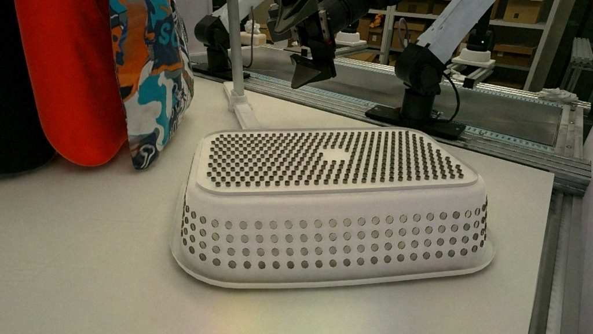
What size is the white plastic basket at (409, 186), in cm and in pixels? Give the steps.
Real size ≈ 31.4 cm
Edges: (175, 210), (487, 204)
Apparent size = sqrt((487 - 175)^2 + (210 - 204)^2) = 312 px
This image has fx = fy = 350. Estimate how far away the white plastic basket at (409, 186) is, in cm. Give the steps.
Depth = focal length * real size / apparent size = 350 * 31.4 / 312 = 35.2 cm
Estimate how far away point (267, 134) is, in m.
0.462
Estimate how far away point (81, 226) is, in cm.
40.7
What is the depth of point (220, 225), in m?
0.324
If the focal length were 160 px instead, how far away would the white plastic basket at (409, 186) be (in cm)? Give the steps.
Depth = focal length * real size / apparent size = 160 * 31.4 / 312 = 16.1 cm
